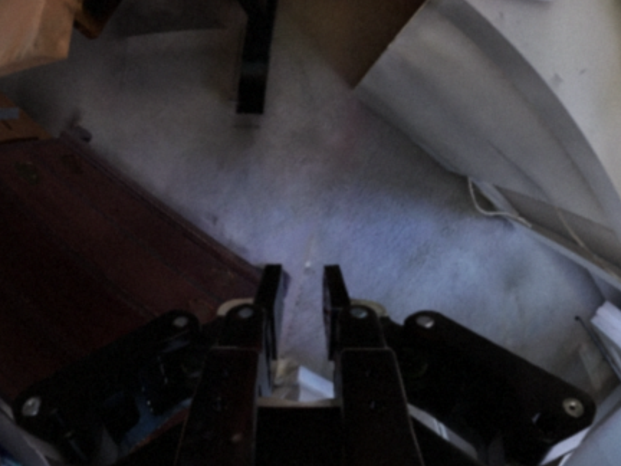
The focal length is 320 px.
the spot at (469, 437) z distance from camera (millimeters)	65
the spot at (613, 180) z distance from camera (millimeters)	201
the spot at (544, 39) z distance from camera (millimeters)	171
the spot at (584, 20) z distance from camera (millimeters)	160
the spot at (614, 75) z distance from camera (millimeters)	172
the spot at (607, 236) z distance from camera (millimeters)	390
